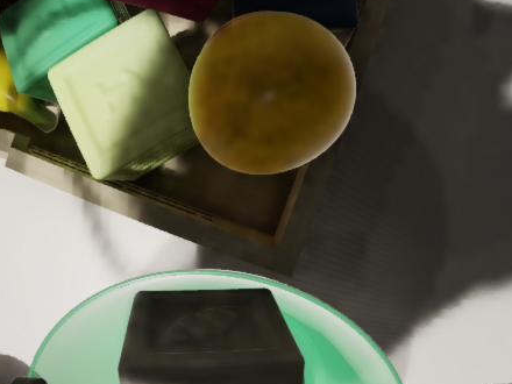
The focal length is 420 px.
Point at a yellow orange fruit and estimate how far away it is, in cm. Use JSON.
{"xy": [255, 72], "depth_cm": 11.6}
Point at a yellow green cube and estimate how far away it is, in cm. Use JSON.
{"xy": [144, 126], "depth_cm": 15.4}
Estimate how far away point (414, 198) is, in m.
0.215
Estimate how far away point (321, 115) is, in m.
0.122
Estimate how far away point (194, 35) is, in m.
0.204
